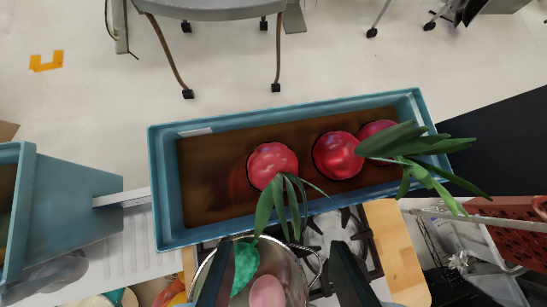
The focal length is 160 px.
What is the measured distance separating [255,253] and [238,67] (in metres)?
1.048

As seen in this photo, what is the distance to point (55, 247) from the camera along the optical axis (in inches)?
5.40

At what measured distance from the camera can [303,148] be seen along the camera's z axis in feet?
0.546

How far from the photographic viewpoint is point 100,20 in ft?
3.237

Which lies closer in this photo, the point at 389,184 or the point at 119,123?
the point at 389,184

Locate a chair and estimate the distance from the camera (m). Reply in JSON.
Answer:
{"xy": [206, 8], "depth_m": 0.531}

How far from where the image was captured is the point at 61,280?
189 millimetres

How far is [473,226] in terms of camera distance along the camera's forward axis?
674mm

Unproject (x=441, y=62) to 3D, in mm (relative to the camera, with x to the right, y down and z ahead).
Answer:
(1213, -657, 1183)

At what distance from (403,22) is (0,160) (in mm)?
1920

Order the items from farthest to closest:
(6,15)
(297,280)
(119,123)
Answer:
(6,15), (119,123), (297,280)

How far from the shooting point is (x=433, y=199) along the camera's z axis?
933mm

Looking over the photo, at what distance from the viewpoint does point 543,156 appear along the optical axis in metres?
0.115

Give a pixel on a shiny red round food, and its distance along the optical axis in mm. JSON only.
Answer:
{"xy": [277, 168], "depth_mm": 136}

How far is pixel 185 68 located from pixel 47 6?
0.906 m

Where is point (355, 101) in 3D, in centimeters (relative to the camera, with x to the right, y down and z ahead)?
(8.2, -5.3, 16.5)

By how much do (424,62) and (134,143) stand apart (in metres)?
1.913

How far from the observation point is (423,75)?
1139 mm
